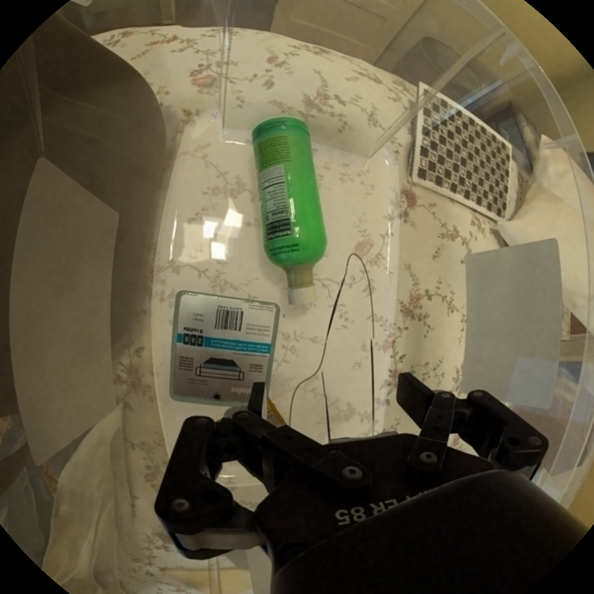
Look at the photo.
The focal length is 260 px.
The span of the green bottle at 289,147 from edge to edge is six centimetres.
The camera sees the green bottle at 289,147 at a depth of twenty-three centimetres.
